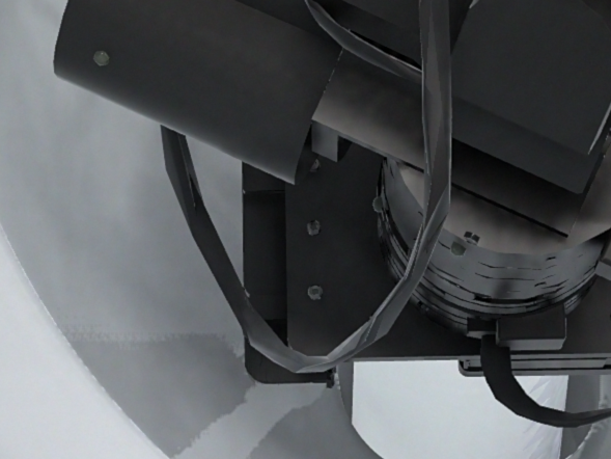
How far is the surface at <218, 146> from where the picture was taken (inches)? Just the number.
24.5
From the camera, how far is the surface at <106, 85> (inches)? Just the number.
24.4
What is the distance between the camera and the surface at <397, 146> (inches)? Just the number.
23.4
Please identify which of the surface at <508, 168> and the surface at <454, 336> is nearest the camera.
surface at <508, 168>
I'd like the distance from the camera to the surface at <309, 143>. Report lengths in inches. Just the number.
24.3
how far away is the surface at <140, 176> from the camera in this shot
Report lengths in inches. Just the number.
29.6
